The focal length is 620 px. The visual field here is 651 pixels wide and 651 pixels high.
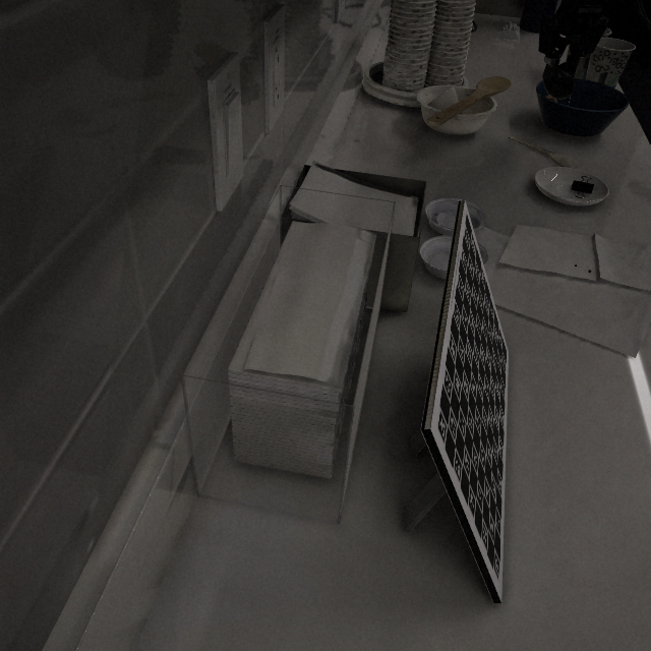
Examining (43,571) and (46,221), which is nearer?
(46,221)

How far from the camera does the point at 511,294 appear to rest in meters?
0.817

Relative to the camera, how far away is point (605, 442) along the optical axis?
0.636 meters

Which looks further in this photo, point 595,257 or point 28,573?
point 595,257

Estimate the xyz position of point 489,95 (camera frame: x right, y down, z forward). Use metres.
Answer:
(0.320, -0.449, 1.212)

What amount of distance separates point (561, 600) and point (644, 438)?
22.1 cm

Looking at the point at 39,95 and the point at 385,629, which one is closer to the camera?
the point at 39,95

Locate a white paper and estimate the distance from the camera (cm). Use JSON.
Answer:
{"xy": [575, 259], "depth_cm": 88.1}

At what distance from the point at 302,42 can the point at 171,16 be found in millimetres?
439

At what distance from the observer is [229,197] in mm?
567

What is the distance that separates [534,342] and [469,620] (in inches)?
14.31

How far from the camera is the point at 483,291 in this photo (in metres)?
0.640

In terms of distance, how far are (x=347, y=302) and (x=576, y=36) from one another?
0.778 metres

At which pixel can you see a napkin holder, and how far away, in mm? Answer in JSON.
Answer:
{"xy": [398, 292], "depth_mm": 762}

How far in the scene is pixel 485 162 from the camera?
1120mm

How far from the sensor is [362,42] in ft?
4.200

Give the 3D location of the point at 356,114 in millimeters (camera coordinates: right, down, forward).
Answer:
(63, -426, 1255)

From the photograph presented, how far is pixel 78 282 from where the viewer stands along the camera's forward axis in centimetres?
33.5

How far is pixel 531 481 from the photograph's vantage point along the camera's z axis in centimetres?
59.5
